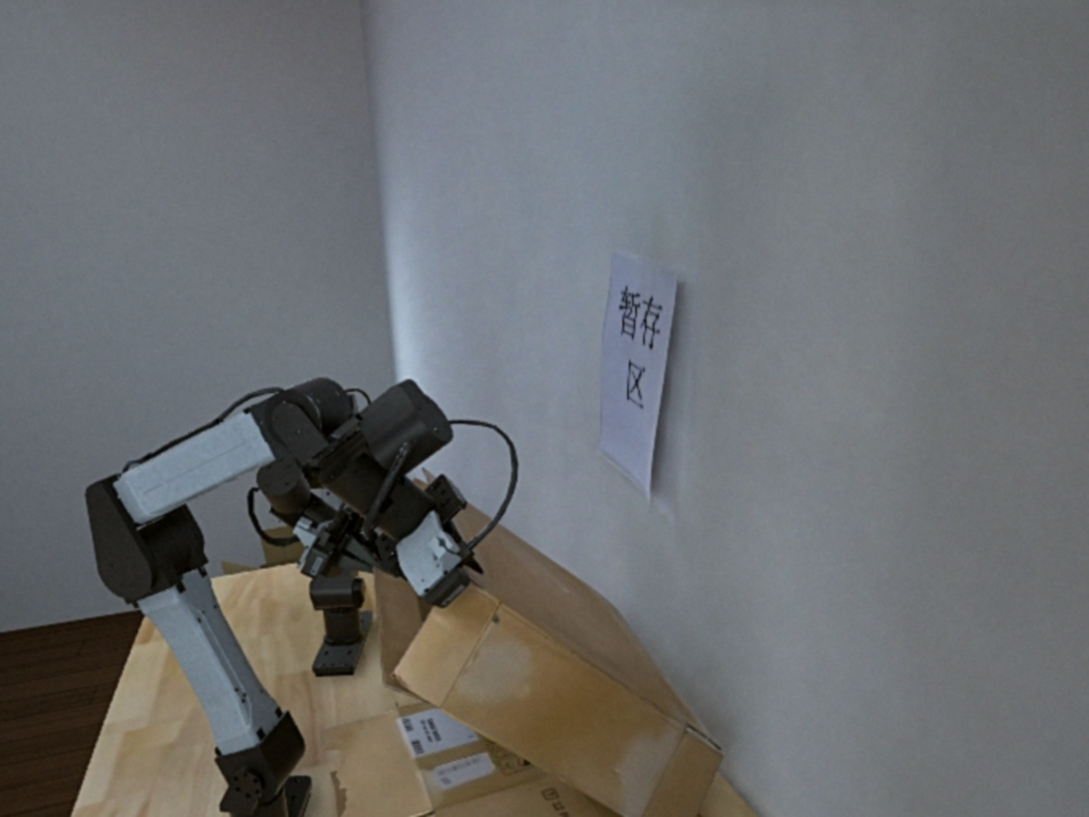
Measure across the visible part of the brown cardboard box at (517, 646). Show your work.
Actual size ≈ 48.8 cm
Endpoints: (372, 567), (722, 758)
Size in pixels = √((722 − 372)² + (758 − 567)²) = 399 px
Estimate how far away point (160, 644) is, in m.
1.360
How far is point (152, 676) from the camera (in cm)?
125.3
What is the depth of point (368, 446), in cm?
66.9
